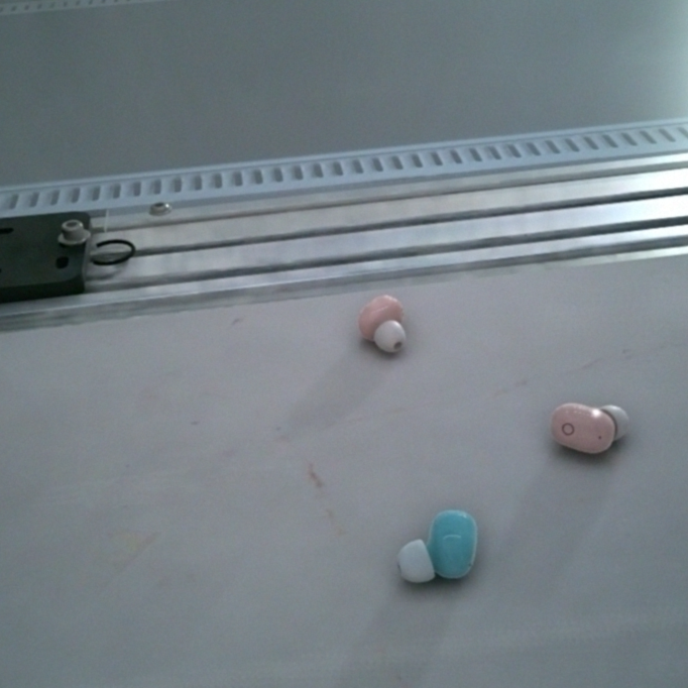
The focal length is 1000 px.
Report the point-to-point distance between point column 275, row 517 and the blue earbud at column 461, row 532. I'd say 65 mm.
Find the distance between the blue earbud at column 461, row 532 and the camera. 296 mm from the camera.
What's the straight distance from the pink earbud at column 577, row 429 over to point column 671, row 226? Roughly 193 mm.
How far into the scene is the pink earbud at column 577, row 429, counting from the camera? Looks like 338 mm.
